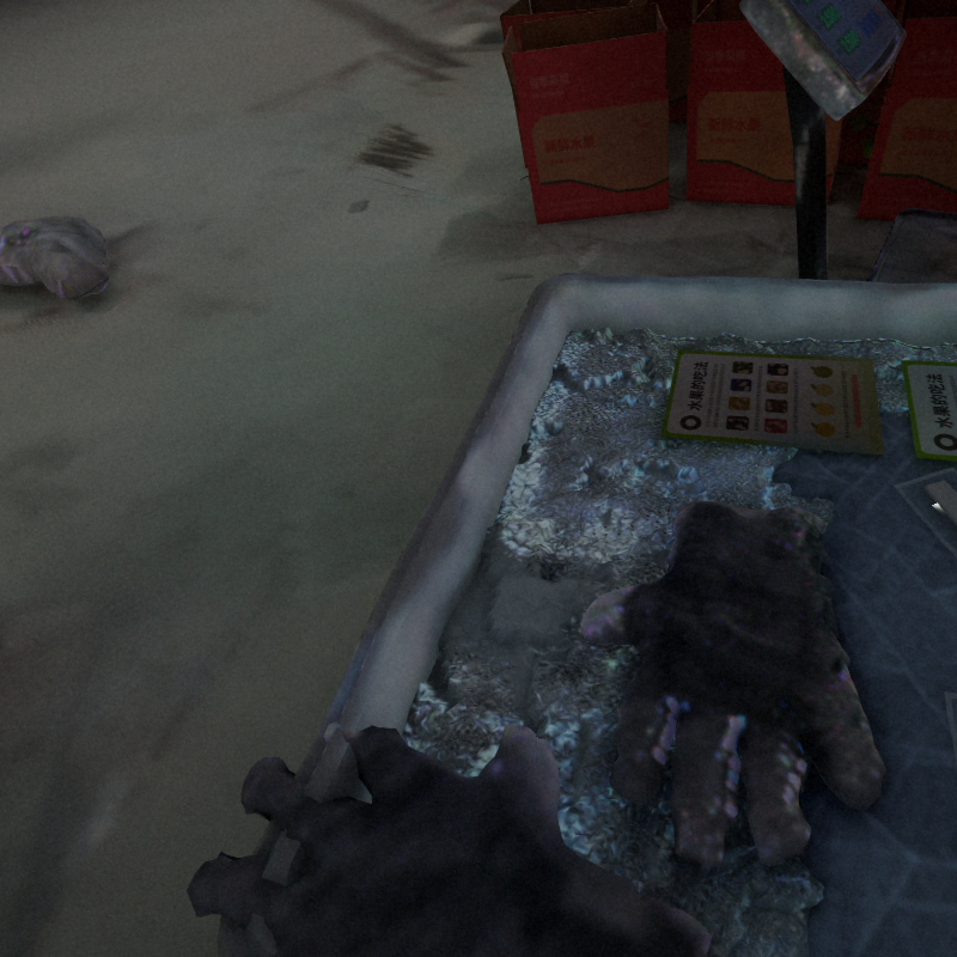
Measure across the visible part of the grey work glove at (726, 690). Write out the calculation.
True span ~ 15.6 cm
Endpoints: (680, 508), (770, 865)
Span in pixels = sqrt((770 - 680)**2 + (865 - 508)**2) = 368 px
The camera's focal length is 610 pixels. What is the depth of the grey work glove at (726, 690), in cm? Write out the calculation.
Depth = focal length * true span / span in pixels = 610 * 15.6 / 368 = 25.9 cm
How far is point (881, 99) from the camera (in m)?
1.09
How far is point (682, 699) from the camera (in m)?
0.25
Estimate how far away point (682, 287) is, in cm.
43.8
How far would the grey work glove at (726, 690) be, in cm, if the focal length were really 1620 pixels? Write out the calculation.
Depth = focal length * true span / span in pixels = 1620 * 15.6 / 368 = 68.7 cm
